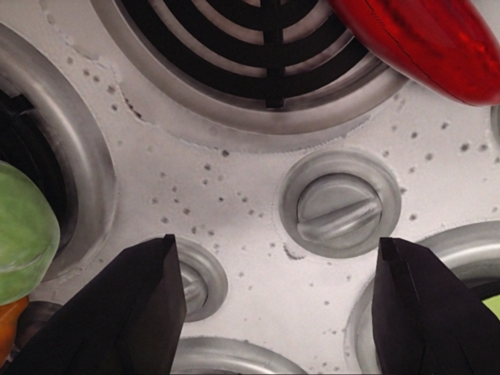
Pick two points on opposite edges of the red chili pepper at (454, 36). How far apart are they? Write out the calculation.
Real size ≈ 2.1 cm
Edge pixels: (418, 65), (482, 15)
Apparent size = √((482 - 418)² + (65 - 15)²) = 81 px
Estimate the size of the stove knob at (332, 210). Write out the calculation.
Real size ≈ 3.4 cm
Edge pixels: (297, 210), (380, 212)
Apparent size = √((380 - 297)² + (212 - 210)²) = 83 px
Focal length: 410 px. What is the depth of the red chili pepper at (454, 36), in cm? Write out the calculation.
Depth = focal length · real size / apparent size = 410 · 2.1 / 81 = 10.6 cm
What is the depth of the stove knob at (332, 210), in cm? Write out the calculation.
Depth = focal length · real size / apparent size = 410 · 3.4 / 83 = 16.8 cm
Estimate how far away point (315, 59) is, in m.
0.152
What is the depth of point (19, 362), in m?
0.068
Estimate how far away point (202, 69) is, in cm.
14.6
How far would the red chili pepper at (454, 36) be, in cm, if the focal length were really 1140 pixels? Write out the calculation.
Depth = focal length · real size / apparent size = 1140 · 2.1 / 81 = 29.6 cm
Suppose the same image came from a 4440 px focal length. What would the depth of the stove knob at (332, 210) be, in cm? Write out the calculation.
Depth = focal length · real size / apparent size = 4440 · 3.4 / 83 = 181.9 cm
